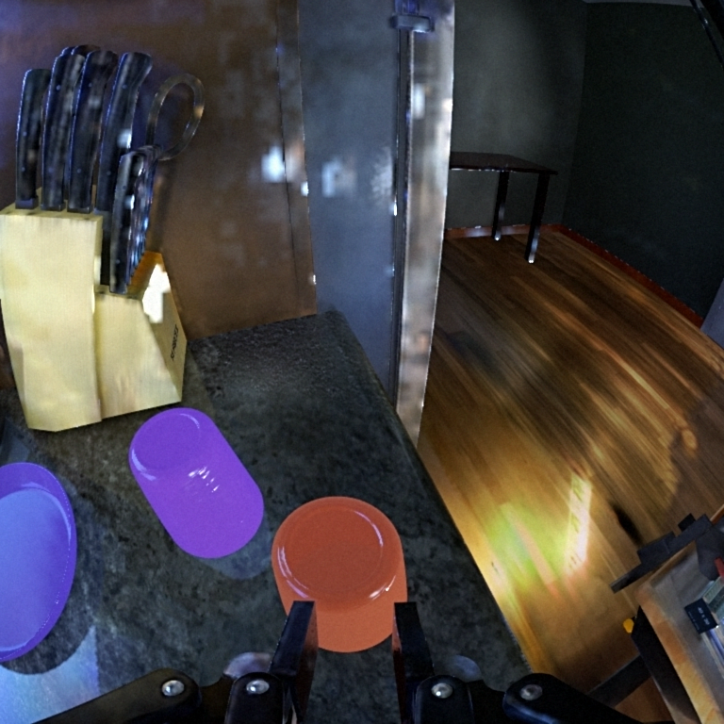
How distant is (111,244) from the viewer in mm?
218

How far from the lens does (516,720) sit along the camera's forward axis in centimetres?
4.6

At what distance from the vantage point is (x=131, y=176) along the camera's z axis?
0.640 feet

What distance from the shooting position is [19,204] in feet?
0.56

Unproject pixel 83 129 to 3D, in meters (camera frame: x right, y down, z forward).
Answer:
(-0.185, -0.155, 0.165)

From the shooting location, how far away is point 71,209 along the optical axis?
19.5 centimetres

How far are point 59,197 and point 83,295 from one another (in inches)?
3.05

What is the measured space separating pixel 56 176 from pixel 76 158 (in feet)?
0.07

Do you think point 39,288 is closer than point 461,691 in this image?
No

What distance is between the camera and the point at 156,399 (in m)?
0.31

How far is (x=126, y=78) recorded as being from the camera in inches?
6.15

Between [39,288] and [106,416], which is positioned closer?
[39,288]

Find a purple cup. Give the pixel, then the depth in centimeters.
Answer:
(186,462), 17.6 centimeters

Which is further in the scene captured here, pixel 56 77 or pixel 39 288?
pixel 39 288

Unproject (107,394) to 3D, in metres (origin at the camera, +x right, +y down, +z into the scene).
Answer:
(-0.233, 0.030, 0.286)

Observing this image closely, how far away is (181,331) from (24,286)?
0.19m

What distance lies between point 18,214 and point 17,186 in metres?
0.02

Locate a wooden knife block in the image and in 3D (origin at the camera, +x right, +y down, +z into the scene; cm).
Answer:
[122,357], at (-20.3, -0.4, 27.1)

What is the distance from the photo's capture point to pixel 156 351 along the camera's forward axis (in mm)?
280
